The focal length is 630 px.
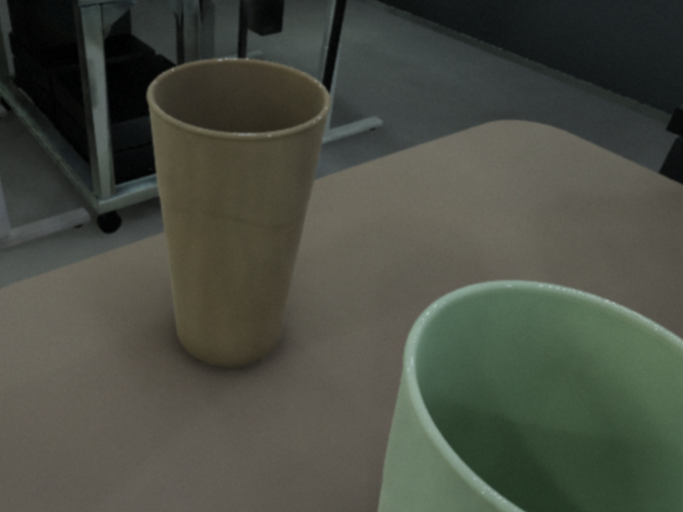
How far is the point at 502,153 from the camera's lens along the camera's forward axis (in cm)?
62.5

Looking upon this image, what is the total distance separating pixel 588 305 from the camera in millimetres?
208

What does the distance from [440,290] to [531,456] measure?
0.21 m

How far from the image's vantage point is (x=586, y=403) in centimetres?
22.3

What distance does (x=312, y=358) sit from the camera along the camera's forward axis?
383 mm

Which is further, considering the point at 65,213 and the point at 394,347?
the point at 65,213

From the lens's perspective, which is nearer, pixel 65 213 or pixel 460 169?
pixel 460 169

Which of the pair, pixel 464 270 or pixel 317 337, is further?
pixel 464 270

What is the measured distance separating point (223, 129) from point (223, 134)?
0.294ft

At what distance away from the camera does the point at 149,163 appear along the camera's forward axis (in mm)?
1920

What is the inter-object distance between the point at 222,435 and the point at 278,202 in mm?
130

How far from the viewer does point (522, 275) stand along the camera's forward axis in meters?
0.48

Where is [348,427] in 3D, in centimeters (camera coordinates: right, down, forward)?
(0.2, 9.2, 35.0)

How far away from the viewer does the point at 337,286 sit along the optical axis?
0.44 metres

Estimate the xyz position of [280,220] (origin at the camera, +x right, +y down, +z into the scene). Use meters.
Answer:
(-0.030, -0.018, 0.302)

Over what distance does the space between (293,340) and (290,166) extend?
0.471 feet

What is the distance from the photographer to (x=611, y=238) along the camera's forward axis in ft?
1.75
